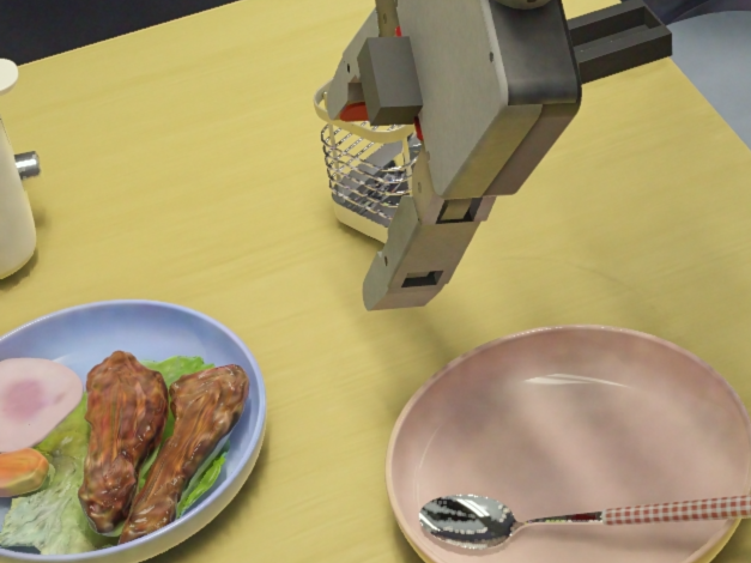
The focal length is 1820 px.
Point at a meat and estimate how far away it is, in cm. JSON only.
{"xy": [117, 461], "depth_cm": 104.6}
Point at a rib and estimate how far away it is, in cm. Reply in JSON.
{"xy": [209, 418], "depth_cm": 107.1}
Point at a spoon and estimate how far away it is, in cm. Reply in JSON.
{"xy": [479, 519], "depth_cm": 103.1}
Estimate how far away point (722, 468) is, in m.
1.039
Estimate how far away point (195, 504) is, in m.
1.062
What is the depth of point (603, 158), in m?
1.270
